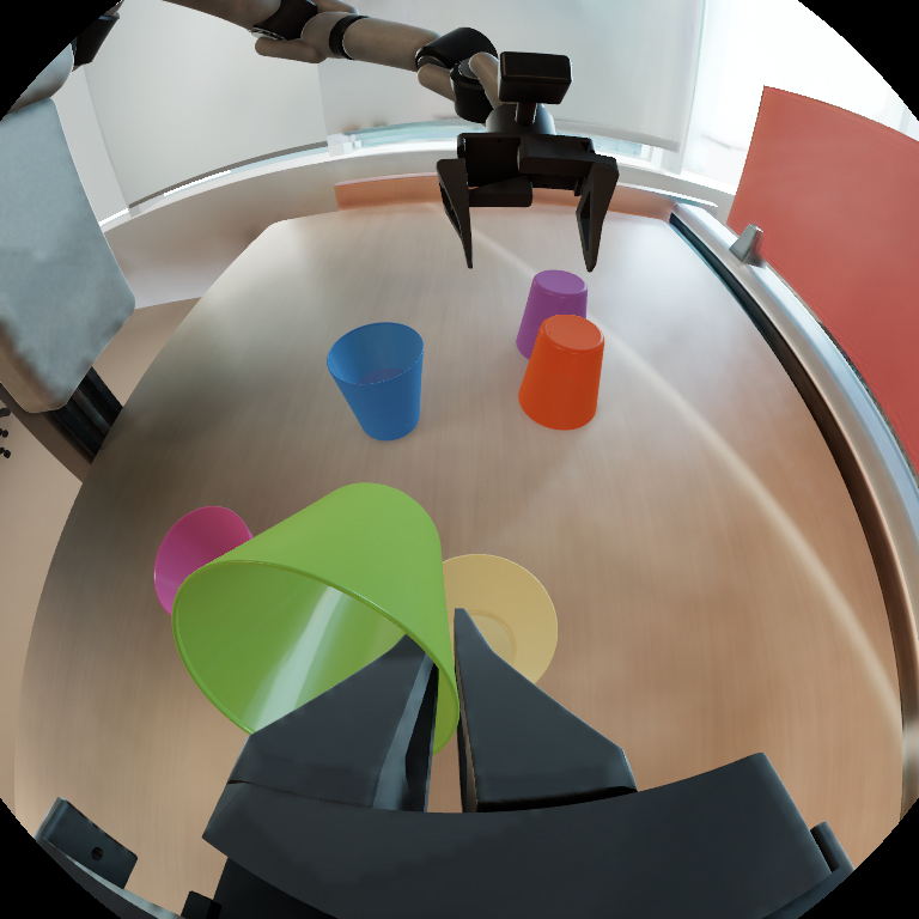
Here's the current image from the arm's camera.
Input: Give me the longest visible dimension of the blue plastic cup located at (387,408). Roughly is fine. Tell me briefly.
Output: Roughly 10 cm.
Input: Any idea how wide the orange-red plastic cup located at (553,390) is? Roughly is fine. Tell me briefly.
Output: About 7 cm.
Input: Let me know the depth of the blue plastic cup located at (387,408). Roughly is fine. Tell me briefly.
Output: About 30 cm.
